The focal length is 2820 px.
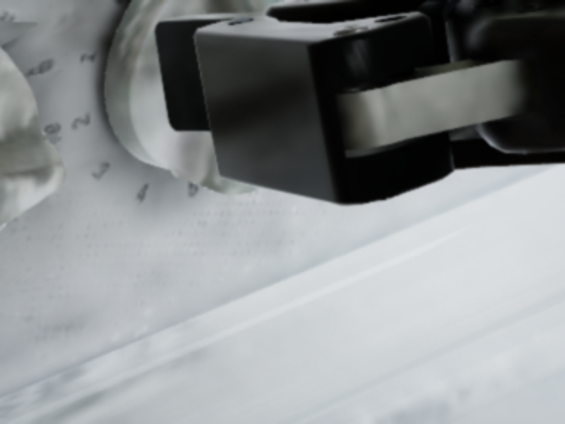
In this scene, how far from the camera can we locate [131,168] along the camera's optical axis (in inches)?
22.89

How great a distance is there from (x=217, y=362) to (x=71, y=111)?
203 mm

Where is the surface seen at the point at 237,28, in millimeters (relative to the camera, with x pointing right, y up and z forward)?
(-8, 31, 478)

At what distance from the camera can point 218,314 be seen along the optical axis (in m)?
0.753

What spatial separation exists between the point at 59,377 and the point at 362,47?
29.8cm

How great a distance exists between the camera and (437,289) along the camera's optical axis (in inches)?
31.55

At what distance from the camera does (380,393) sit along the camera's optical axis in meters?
0.775

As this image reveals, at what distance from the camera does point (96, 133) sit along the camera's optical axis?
57.0 cm

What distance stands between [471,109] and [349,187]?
0.95 inches

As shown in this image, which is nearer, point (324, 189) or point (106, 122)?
point (324, 189)

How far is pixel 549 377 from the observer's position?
0.806 meters

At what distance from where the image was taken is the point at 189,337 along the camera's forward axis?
0.748m

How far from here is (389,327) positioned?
0.789 metres

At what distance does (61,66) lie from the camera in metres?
0.555

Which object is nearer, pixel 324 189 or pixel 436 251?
pixel 324 189

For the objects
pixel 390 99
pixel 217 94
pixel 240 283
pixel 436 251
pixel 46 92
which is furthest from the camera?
pixel 436 251

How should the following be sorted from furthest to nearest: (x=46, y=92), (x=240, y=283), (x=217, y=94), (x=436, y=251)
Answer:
(x=436, y=251)
(x=240, y=283)
(x=46, y=92)
(x=217, y=94)

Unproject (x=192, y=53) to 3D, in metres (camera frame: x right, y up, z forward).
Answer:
(-0.017, 0.030, 0.532)

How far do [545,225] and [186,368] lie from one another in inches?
5.31

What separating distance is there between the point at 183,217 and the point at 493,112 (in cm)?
15.8

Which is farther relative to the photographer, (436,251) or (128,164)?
(436,251)

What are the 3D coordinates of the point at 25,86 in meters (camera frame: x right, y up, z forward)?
(-0.049, 0.024, 0.538)

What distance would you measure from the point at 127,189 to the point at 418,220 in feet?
0.315
